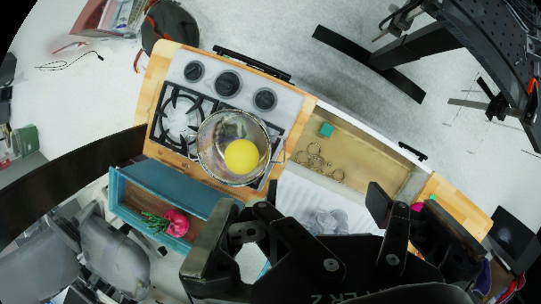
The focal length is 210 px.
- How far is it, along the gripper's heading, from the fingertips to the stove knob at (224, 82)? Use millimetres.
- 231 millimetres
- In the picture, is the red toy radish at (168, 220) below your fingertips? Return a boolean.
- true
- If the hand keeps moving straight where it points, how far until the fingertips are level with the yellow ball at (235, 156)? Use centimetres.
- 16.4 centimetres
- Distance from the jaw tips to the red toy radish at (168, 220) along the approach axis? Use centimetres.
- 9.1 centimetres
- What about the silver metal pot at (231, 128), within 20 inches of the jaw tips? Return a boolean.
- true
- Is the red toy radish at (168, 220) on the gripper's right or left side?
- left
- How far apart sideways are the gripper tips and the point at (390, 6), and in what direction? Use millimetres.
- 175 millimetres to the right
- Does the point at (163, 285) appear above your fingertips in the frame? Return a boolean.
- false
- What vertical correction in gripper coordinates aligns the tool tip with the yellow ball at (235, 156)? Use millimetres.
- 25 millimetres down
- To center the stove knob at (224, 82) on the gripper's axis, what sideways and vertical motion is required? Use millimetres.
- 145 millimetres to the left and 97 millimetres up
